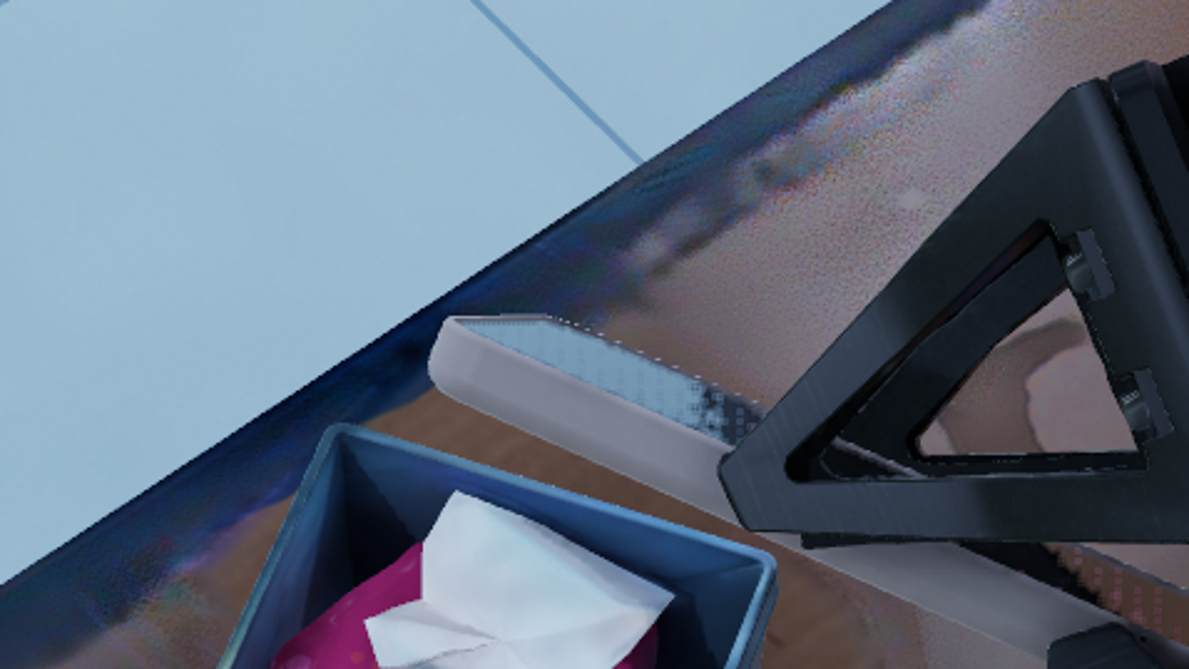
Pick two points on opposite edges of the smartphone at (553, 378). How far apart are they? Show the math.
Actual size ≈ 4.8 cm
Endpoints: (440, 329), (723, 453)
Apparent size = sqrt((723 - 440)^2 + (453 - 329)^2) = 309 px
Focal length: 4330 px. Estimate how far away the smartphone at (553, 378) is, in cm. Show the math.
Distance from the camera = focal length * actual size / apparent size = 4330 * 4.8 / 309 = 67.3 cm
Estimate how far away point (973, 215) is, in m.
0.61
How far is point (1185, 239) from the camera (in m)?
0.59
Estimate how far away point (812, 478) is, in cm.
63.2
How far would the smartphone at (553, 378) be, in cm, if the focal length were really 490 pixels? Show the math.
Distance from the camera = focal length * actual size / apparent size = 490 * 4.8 / 309 = 7.6 cm
